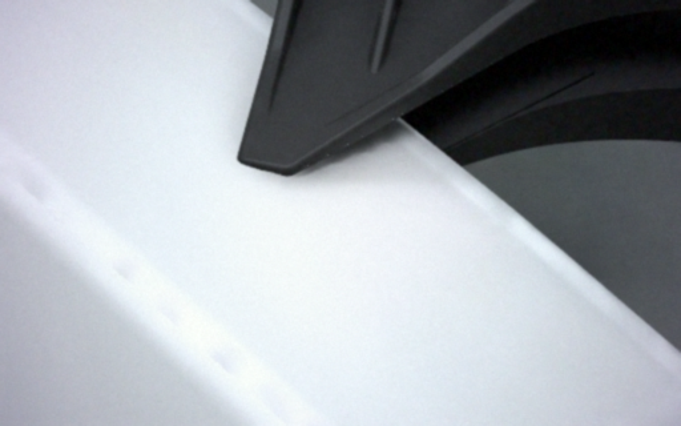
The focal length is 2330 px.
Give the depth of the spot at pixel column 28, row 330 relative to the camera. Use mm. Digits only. 477
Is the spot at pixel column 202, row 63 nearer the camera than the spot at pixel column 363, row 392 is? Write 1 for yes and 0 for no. 0
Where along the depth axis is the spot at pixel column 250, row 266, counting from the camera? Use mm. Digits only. 469
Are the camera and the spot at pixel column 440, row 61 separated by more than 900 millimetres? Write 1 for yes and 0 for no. 0
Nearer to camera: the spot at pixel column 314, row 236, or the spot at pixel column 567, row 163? spot at pixel column 314, row 236
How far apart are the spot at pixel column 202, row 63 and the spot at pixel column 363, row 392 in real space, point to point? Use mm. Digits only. 108
